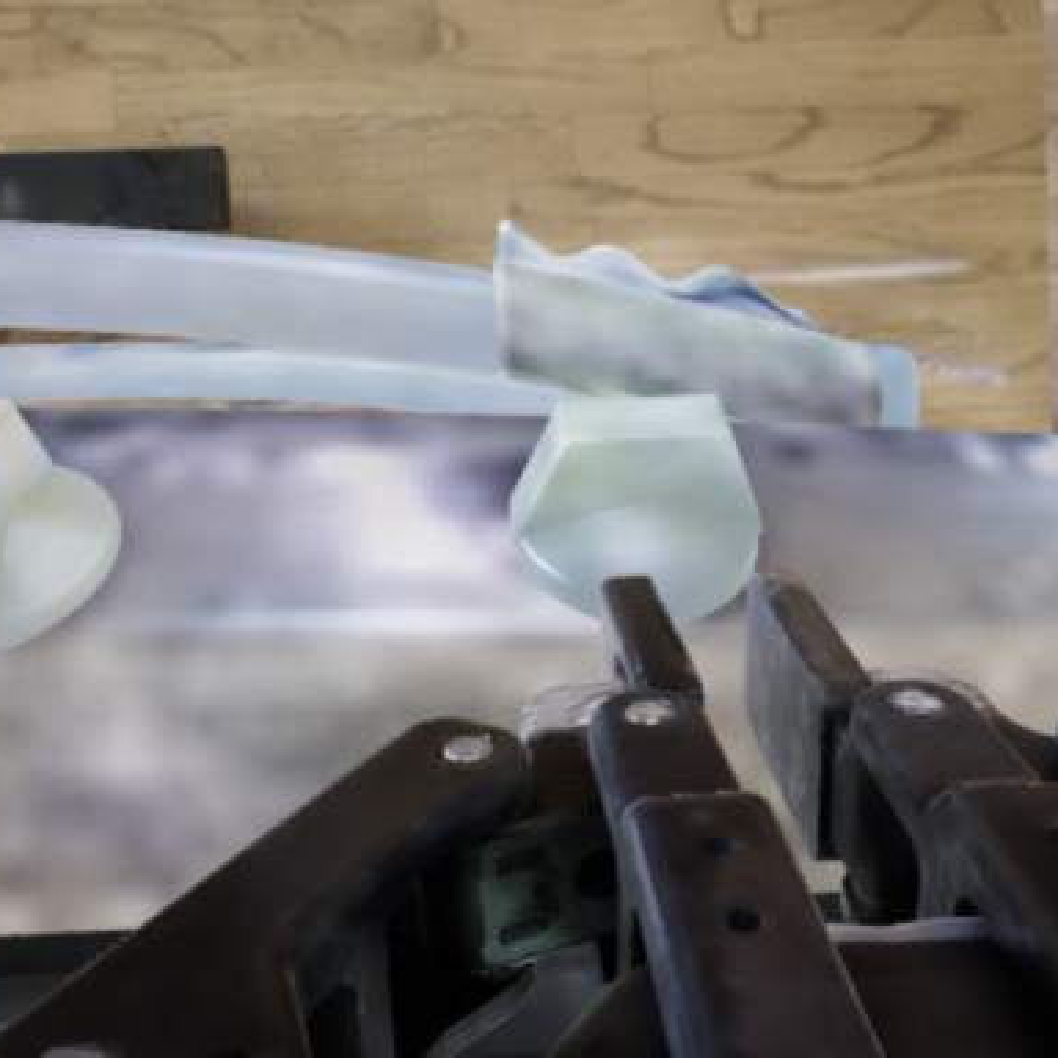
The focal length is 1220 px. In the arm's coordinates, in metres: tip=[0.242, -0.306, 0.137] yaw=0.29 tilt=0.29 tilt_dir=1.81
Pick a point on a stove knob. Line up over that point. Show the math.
Stove knob: at (659, 475)
Where the gripper would land: (636, 593)
Error right in the picture ≈ 0.006 m
Error up in the picture ≈ 0.022 m
Picture right, in the arm's axes = (cos(yaw), sin(yaw)) = (cos(0.29), sin(0.29)) = (0.958, 0.286)
Picture up, in the arm's axes = (-sin(yaw), cos(yaw)) = (-0.286, 0.958)
Move = error right × picture right + error up × picture up = 0.006 × (0.958, 0.286) + 0.022 × (-0.286, 0.958) = (-0.001, 0.023) m
New position = tip + move = (0.242, -0.306) + (-0.001, 0.023) = (0.241, -0.283) m
Length of the move = √((-0.001)² + 0.023²) = 0.023 m
Lined up before the move (within 0.02 m)? 0.023 ≥ 0.02, so no
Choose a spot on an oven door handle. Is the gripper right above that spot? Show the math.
Oven door handle: at (161, 276)
Where the gripper would land: (636, 593)
Error right in the picture ≈ -0.102 m
Error up in the picture ≈ 0.073 m
Picture right, in the arm's axes = (cos(yaw), sin(yaw)) = (cos(0.29), sin(0.29)) = (0.958, 0.286)
Picture up, in the arm's axes = (-sin(yaw), cos(yaw)) = (-0.286, 0.958)
Move = error right × picture right + error up × picture up = -0.102 × (0.958, 0.286) + 0.073 × (-0.286, 0.958) = (-0.119, 0.041) m
New position = tip + move = (0.242, -0.306) + (-0.119, 0.041) = (0.123, -0.265) m
Length of the move = √((-0.119)² + 0.041²) = 0.126 m
Lined up (within 0.02 m)? 0.126 ≥ 0.02, so no
